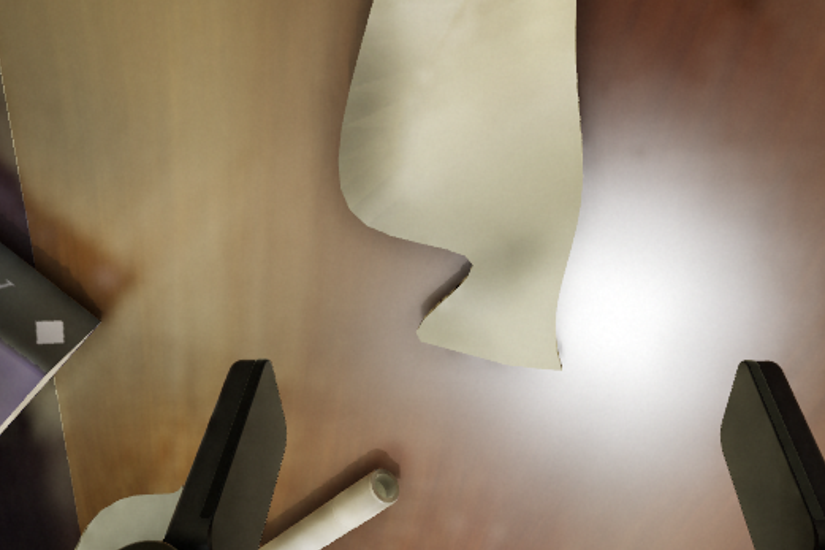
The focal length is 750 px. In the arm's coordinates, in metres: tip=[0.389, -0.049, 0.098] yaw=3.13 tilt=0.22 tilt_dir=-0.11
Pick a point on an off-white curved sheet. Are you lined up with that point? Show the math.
Off-white curved sheet: at (429, 145)
Where the gripper would land: (545, 203)
Error right in the picture ≈ -0.028 m
Error up in the picture ≈ 0.016 m
Picture right, in the arm's axes = (cos(yaw), sin(yaw)) = (cos(3.13), sin(3.13)) = (-1.000, 0.012)
Picture up, in the arm's axes = (-sin(yaw), cos(yaw)) = (-0.012, -1.000)
Move = error right × picture right + error up × picture up = -0.028 × (-1.000, 0.012) + 0.016 × (-0.012, -1.000) = (0.028, -0.016) m
Goal = tip + move = (0.389, -0.049) + (0.028, -0.016) = (0.417, -0.065) m
Length of the move = √(0.028² + (-0.016)²) = 0.032 m
Lined up (within 0.02 m)? 0.032 ≥ 0.02, so no
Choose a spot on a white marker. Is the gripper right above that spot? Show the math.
White marker: at (326, 531)
Where the gripper would land: (545, 203)
Error right in the picture ≈ -0.073 m
Error up in the picture ≈ -0.144 m
Picture right, in the arm's axes = (cos(yaw), sin(yaw)) = (cos(3.13), sin(3.13)) = (-1.000, 0.012)
Picture up, in the arm's axes = (-sin(yaw), cos(yaw)) = (-0.012, -1.000)
Move = error right × picture right + error up × picture up = -0.073 × (-1.000, 0.012) + (-0.144) × (-0.012, -1.000) = (0.075, 0.143) m
Goal = tip + move = (0.389, -0.049) + (0.075, 0.143) = (0.464, 0.094) m
Length of the move = √(0.075² + 0.143²) = 0.161 m
Lined up (within 0.02 m)? 0.161 ≥ 0.02, so no
